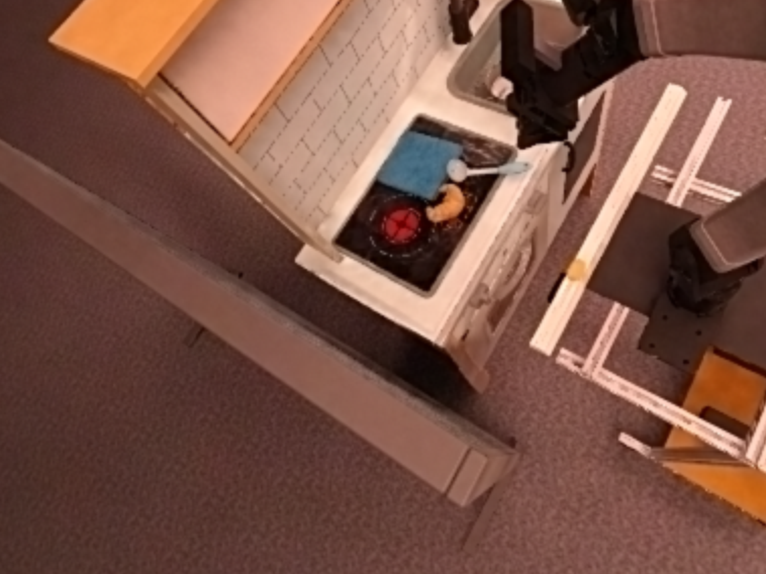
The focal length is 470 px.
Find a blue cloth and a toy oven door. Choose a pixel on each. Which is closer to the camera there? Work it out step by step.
Blue cloth: at (421, 166), depth ≈ 75.5 cm
Toy oven door: at (524, 255), depth ≈ 83.2 cm
Depths: 75.5 < 83.2
Answer: blue cloth
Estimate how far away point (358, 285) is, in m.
0.716
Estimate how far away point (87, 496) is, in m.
1.378
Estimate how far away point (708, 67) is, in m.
1.440
